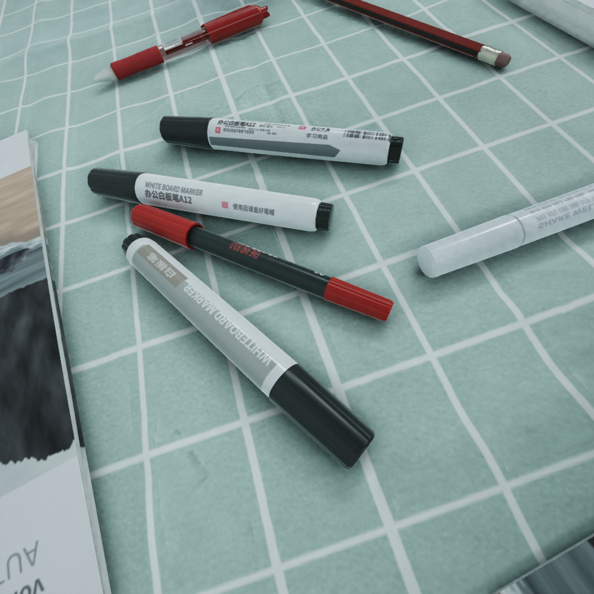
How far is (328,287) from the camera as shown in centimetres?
13.6

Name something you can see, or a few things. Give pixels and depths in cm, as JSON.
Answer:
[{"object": "black marker", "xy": [227, 252], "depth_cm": 15.2}, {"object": "red pen", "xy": [123, 67], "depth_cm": 24.3}]

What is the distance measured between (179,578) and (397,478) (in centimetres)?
7.9

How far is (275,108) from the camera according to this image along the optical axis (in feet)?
0.70

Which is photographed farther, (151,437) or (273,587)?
(151,437)

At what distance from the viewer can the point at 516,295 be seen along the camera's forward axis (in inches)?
5.32

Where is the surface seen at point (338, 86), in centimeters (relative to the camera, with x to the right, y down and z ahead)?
(2.7, -13.8, 21.4)

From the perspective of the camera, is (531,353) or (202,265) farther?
(202,265)

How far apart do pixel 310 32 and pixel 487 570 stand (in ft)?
1.07

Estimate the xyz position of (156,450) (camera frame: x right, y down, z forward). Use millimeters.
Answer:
(-54, 59, 125)

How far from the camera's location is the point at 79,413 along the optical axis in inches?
5.43

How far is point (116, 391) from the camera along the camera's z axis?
0.460 ft

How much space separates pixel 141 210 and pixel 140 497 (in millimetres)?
129

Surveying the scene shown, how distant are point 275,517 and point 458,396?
0.258 feet

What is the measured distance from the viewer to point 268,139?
178 mm

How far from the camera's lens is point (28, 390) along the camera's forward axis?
0.13 m

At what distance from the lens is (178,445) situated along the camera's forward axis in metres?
0.13
